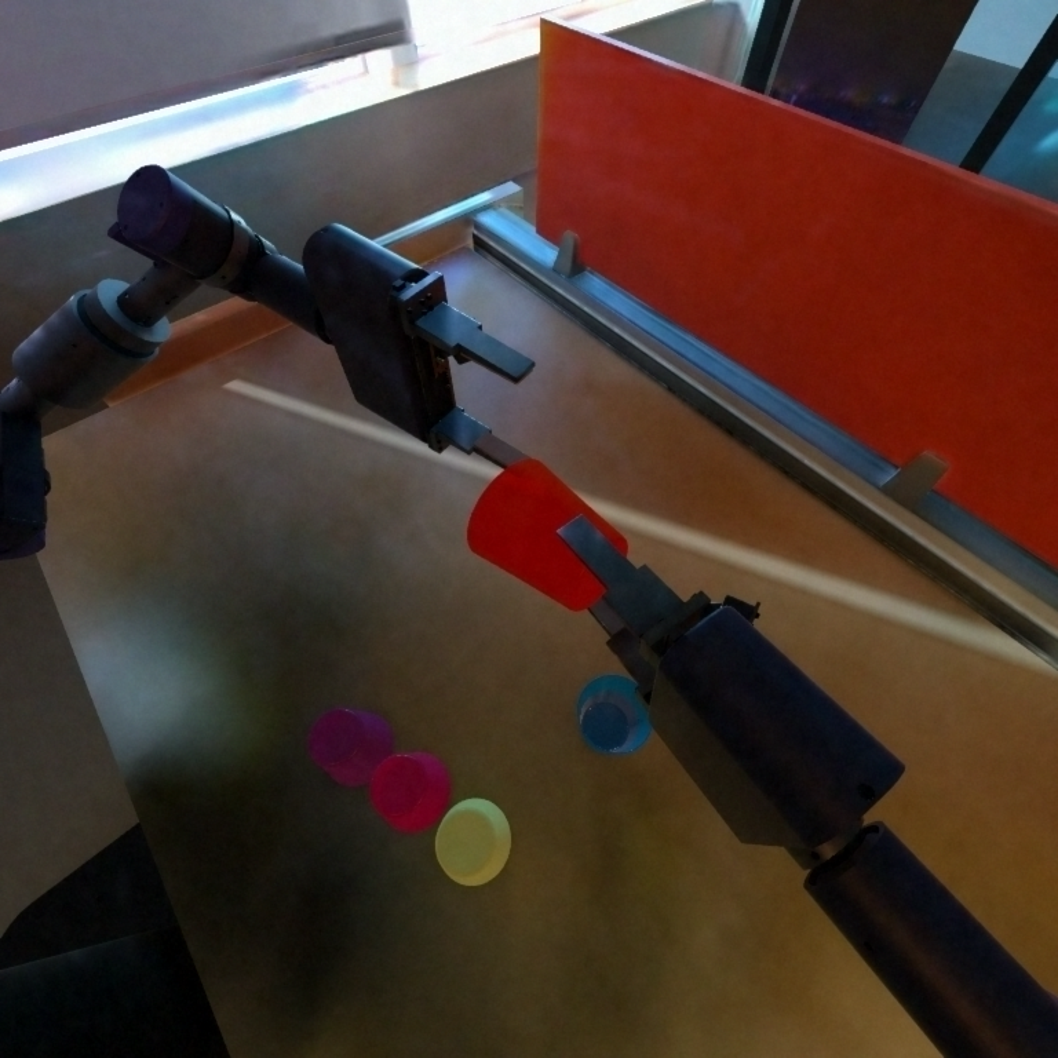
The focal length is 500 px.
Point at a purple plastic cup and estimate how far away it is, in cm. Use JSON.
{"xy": [364, 736], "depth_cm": 51.5}
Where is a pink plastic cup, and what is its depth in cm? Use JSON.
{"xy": [397, 796], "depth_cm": 48.5}
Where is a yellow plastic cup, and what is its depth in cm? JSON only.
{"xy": [460, 842], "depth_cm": 46.6}
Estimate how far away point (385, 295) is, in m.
0.327
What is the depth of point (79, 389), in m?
0.475
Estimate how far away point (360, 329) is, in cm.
36.8
